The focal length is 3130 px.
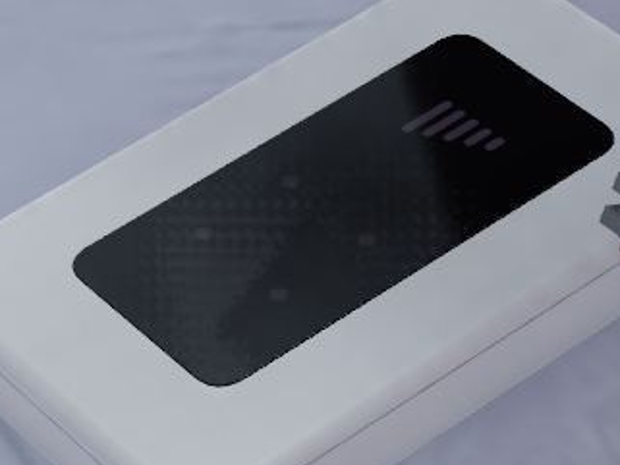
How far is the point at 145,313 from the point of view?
37.7cm

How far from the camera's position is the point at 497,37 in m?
0.412

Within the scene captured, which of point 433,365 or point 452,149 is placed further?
point 452,149

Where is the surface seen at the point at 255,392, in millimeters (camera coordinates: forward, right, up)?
(366, -6, -19)

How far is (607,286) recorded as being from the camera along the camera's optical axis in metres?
0.384

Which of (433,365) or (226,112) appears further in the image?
(226,112)

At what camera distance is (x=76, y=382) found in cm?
37.0

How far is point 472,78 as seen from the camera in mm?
405

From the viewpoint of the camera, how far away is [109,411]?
14.40 inches

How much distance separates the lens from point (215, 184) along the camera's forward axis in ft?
1.292

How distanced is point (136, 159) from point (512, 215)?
0.049 m

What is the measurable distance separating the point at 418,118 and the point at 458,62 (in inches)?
0.48

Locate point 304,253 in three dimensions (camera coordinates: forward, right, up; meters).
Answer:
(0.383, -0.001, -0.003)

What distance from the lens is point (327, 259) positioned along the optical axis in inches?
15.04
